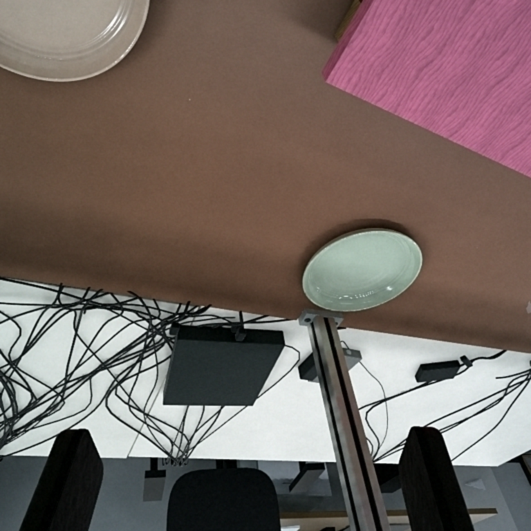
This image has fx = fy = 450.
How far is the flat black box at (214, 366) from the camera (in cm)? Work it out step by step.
Real span ≈ 20.9 cm
Edge pixels: (168, 364), (271, 370)
Span in the image = √((271 − 168)² + (370 − 364)²) = 103 px
Depth = focal length × real span / span in the image = 450 × 20.9 / 103 = 91.3 cm
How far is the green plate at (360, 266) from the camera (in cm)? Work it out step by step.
Real span ≈ 19.9 cm
Edge pixels: (303, 288), (420, 249)
Span in the image = √((420 − 303)² + (288 − 249)²) = 123 px
Depth = focal length × real span / span in the image = 450 × 19.9 / 123 = 72.8 cm
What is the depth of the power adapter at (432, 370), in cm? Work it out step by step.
Real span ≈ 10.0 cm
Edge pixels: (415, 373), (459, 368)
Span in the image = √((459 − 415)² + (373 − 368)²) = 44 px
Depth = focal length × real span / span in the image = 450 × 10.0 / 44 = 102.3 cm
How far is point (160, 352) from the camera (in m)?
0.900
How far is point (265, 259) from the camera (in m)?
0.725
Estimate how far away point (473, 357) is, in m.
1.070
